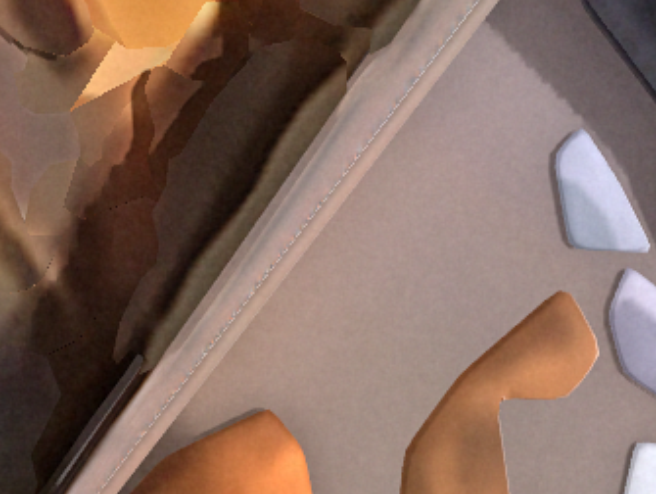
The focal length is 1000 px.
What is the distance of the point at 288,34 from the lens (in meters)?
0.20

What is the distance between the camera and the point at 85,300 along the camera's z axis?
22.4cm

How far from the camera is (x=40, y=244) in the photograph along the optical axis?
0.711 ft

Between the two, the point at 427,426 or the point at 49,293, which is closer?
the point at 427,426

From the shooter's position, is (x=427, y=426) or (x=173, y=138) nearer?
(x=427, y=426)

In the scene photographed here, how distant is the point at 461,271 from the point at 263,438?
5.8cm

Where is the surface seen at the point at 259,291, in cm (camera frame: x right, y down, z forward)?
(-1.1, 0.7, 16.7)

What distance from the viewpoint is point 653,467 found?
0.23 m

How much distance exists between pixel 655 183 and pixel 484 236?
0.128ft

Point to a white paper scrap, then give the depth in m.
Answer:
[608,204], 0.216 m

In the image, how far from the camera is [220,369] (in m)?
0.23

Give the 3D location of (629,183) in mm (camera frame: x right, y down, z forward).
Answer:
(66, -14, 218)

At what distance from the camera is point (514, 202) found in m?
0.22

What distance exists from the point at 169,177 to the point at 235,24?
1.55 inches

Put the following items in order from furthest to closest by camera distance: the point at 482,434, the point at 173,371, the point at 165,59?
the point at 165,59 > the point at 173,371 > the point at 482,434

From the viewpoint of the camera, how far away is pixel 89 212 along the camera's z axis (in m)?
0.21

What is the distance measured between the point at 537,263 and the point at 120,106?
0.10 m

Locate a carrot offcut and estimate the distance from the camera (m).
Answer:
[437,473], 0.154 m

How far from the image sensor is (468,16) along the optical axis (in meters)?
0.16
